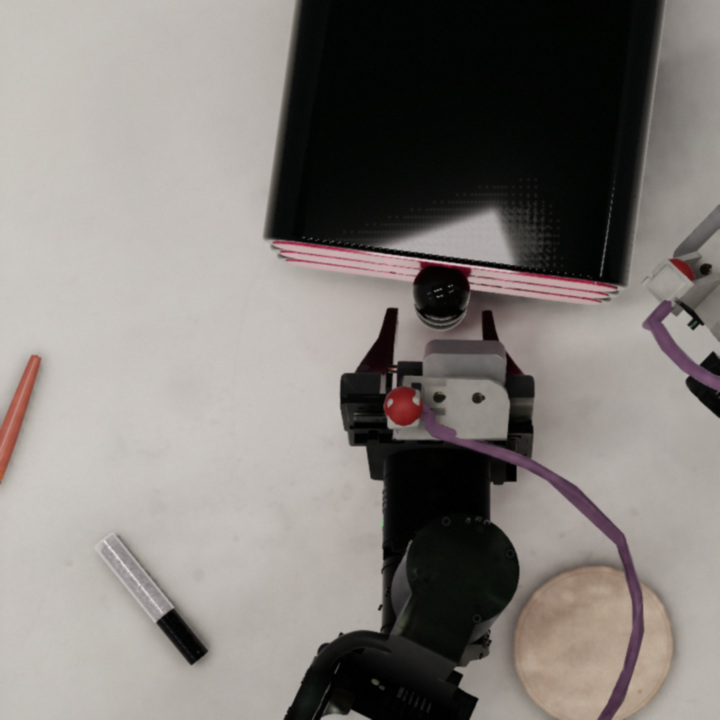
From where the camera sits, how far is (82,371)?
4.864 ft

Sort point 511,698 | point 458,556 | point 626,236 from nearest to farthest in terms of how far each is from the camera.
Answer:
point 458,556 < point 626,236 < point 511,698

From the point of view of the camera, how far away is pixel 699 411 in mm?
1471

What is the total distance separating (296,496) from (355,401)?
0.19 m

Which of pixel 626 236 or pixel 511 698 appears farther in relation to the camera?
pixel 511 698

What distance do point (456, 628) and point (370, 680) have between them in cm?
8.4

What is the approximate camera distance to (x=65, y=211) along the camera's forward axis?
1487 millimetres

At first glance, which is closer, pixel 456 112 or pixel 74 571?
pixel 456 112

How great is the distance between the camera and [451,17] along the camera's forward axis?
1.30 m

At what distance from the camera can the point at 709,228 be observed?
119.4 centimetres

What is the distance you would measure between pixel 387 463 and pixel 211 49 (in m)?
0.31

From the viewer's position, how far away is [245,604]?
4.837 feet

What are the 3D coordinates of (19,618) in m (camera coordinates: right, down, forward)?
(-0.203, 0.154, 1.478)

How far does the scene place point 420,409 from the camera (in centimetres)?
122.0

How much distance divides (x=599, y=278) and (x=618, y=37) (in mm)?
127

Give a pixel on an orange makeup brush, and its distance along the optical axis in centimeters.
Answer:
[21, 400], 147.2 centimeters

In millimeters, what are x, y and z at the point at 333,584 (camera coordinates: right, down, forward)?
(-16, 133, 1473)

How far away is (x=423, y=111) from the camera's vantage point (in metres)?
1.30
